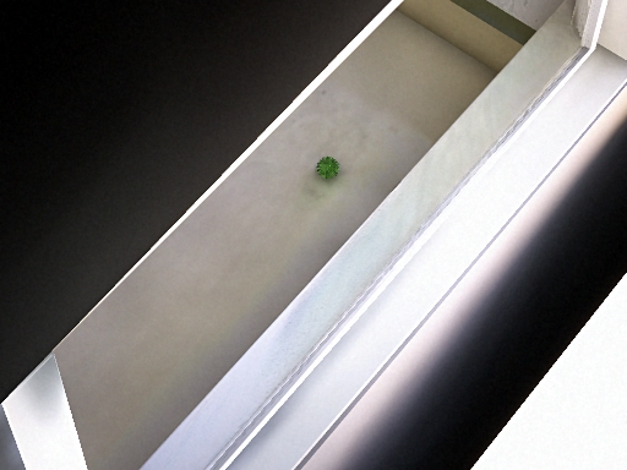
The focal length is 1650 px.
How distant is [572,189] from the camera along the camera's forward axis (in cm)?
272.5

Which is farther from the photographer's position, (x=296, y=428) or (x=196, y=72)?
(x=296, y=428)

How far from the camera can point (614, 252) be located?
347.7 cm

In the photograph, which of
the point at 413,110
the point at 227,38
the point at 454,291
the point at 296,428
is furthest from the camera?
the point at 413,110

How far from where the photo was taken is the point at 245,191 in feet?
9.26

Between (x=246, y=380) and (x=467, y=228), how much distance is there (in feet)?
1.34

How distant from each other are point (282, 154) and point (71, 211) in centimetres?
164.7

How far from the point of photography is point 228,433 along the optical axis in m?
2.29

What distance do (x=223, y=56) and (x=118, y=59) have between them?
15.8cm

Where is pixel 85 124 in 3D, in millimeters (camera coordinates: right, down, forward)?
(-161, -78, 1162)

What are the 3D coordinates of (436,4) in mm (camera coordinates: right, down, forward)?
(219, -410, 2924)

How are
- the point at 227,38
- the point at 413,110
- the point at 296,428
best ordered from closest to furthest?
1. the point at 227,38
2. the point at 296,428
3. the point at 413,110

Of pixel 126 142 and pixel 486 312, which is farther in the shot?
pixel 486 312

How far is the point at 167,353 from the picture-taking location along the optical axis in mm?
2668

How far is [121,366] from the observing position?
8.711 ft

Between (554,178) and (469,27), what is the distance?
45.9 centimetres

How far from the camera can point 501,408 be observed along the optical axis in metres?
3.42

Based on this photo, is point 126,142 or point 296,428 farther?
point 296,428

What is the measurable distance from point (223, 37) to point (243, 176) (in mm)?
1570

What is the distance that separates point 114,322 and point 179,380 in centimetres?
15.1

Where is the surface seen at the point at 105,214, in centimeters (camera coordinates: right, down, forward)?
(-16.1, -1.6, 127.7)

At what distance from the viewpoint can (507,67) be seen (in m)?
2.61

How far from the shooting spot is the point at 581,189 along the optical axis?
109.65 inches
